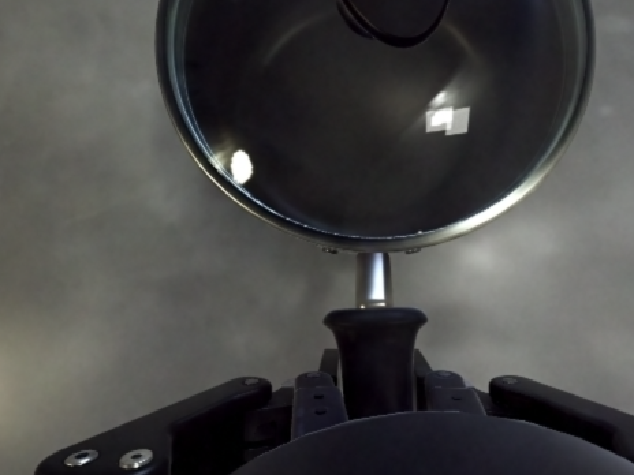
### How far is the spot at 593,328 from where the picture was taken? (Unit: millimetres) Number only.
209

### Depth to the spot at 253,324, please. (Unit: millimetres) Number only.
223

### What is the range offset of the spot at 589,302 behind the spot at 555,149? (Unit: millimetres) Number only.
74

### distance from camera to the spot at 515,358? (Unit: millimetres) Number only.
210

